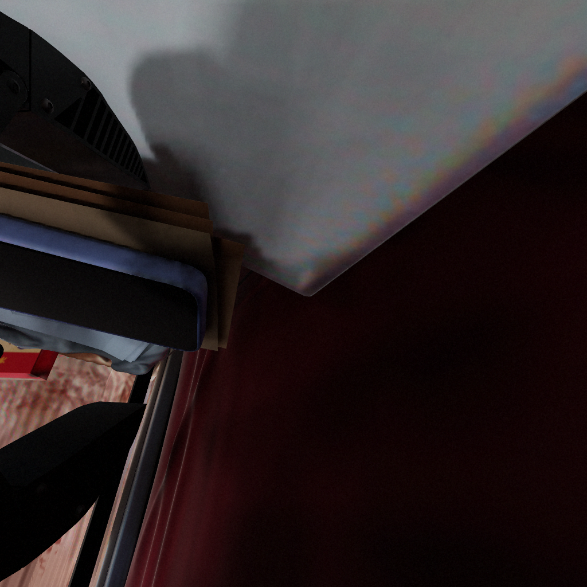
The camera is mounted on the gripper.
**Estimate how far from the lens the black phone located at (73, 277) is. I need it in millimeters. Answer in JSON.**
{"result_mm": 149}

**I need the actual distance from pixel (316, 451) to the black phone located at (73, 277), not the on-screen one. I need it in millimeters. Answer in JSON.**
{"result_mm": 438}

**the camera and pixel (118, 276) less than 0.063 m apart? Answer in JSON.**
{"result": false}

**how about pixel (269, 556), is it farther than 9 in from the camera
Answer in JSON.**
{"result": true}

